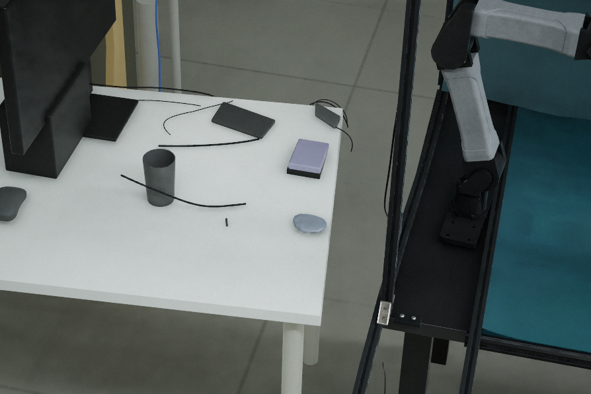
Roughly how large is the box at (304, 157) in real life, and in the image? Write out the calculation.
True span ≈ 6.7 cm
Opposite edges: (291, 155), (324, 161)
Span in the image = √((324 − 291)² + (161 − 155)²) = 34 px
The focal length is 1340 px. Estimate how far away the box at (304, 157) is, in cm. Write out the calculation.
Depth = focal length × true span ÷ span in the image = 1340 × 6.7 ÷ 34 = 264.1 cm
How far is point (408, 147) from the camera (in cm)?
397.5
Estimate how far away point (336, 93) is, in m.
4.189
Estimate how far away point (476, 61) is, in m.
2.344
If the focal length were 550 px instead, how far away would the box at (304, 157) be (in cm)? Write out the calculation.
Depth = focal length × true span ÷ span in the image = 550 × 6.7 ÷ 34 = 108.4 cm
